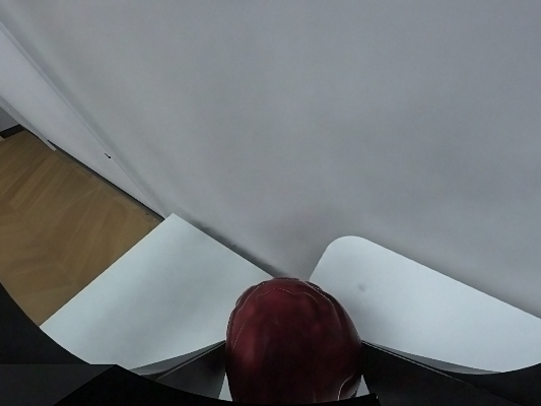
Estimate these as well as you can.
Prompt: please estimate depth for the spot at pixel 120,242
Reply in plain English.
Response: The estimated depth of the spot at pixel 120,242 from the camera is 1.165 metres.

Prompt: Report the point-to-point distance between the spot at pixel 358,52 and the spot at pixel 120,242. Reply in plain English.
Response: Measured point to point, the spot at pixel 358,52 and the spot at pixel 120,242 are 1.382 metres apart.

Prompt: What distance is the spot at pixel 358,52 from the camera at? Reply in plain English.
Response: The distance from the camera to the spot at pixel 358,52 comes out to 0.114 metres.

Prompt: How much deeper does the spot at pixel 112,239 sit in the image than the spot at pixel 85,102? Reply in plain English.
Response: The camera's distance to the spot at pixel 112,239 is greater than its distance to the spot at pixel 85,102 by 0.714 metres.

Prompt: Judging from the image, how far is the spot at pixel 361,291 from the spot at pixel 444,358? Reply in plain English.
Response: Going straight from the spot at pixel 361,291 to the spot at pixel 444,358 covers 0.062 metres.

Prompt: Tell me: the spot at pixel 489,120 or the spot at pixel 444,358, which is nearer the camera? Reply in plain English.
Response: The nearer to the camera, of the spot at pixel 489,120 and the spot at pixel 444,358, is the spot at pixel 489,120.

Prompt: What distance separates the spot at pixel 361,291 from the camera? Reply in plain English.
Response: Along the camera's viewing axis, the spot at pixel 361,291 is 0.167 metres out.

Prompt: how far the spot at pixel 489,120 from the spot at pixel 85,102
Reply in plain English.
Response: The distance from the spot at pixel 489,120 to the spot at pixel 85,102 is 0.651 metres.

